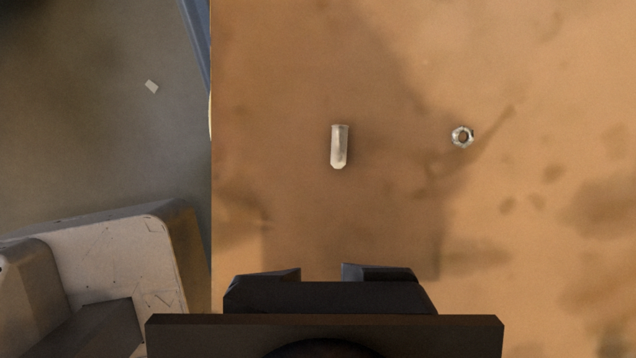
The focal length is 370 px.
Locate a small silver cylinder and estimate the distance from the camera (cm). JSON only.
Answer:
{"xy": [335, 145], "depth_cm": 21.4}

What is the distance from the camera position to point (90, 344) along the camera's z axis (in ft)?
2.369

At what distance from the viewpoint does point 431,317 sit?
0.109 metres

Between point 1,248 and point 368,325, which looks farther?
point 1,248

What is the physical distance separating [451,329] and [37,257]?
97.7 centimetres

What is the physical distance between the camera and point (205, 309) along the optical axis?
3.264ft

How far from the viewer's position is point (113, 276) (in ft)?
2.869

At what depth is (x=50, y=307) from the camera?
2.723 feet

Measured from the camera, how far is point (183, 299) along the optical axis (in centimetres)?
88.3

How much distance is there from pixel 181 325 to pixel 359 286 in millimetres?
59

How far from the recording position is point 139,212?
0.886 m

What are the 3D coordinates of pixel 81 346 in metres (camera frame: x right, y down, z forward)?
(-0.443, 0.314, 0.701)

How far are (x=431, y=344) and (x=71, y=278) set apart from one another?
0.999 m

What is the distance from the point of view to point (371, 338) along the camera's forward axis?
106 millimetres

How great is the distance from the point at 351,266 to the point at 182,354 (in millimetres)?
78

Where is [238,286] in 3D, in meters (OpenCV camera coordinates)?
(-0.028, 0.037, 0.130)

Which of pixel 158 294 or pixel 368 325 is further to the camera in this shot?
pixel 158 294

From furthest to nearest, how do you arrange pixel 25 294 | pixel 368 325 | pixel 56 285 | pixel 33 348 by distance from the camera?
1. pixel 56 285
2. pixel 25 294
3. pixel 33 348
4. pixel 368 325

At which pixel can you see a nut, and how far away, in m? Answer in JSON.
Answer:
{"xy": [456, 140], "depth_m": 0.218}
